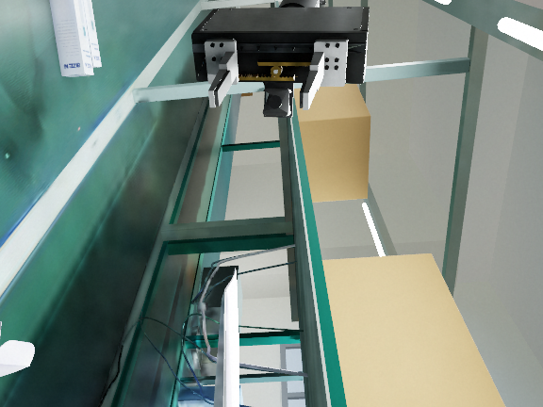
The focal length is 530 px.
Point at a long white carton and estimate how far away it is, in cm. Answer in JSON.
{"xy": [72, 18], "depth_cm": 94.7}
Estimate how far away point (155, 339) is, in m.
1.477
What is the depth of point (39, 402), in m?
0.814
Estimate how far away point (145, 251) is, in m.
1.488
